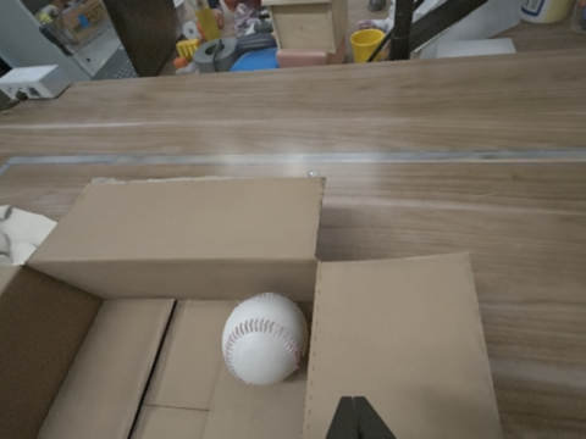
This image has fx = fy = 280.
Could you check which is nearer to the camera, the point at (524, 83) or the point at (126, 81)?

point at (524, 83)

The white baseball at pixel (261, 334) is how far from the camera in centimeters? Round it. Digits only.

21

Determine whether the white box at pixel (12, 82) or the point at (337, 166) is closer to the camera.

point at (337, 166)

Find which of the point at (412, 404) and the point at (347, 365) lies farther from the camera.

point at (347, 365)

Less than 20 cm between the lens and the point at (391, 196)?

no

